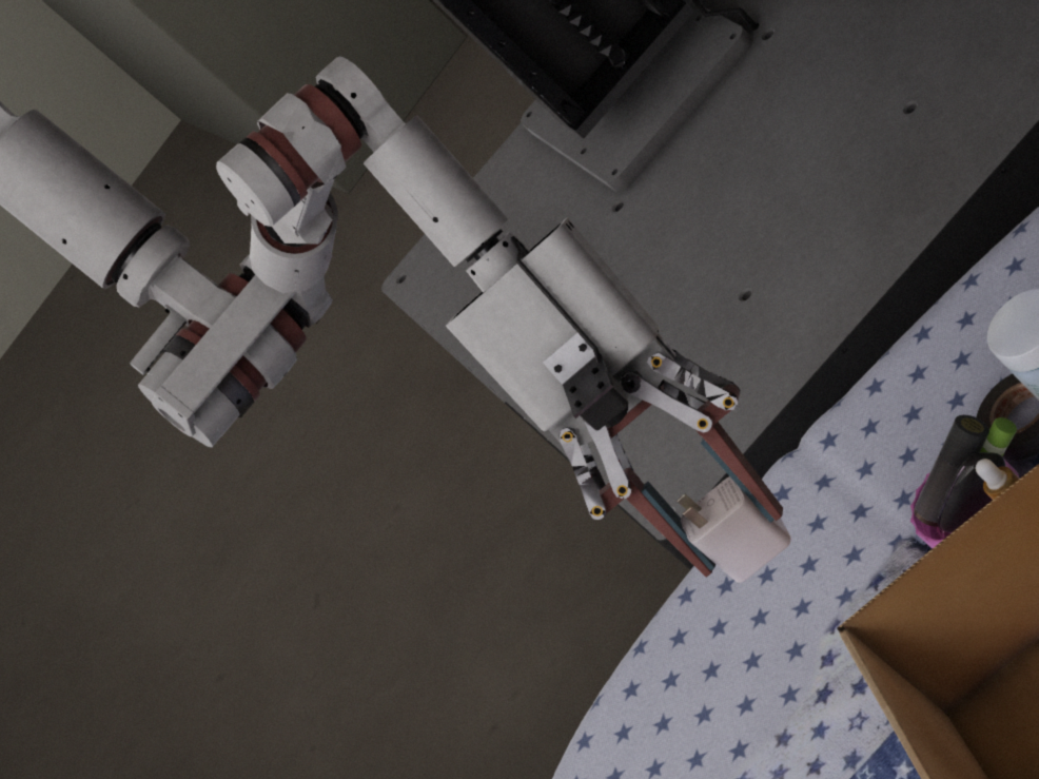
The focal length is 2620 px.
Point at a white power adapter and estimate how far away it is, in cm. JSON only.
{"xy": [708, 522], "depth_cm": 145.1}
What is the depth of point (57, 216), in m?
1.751
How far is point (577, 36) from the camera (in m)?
2.197
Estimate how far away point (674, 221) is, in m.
2.116
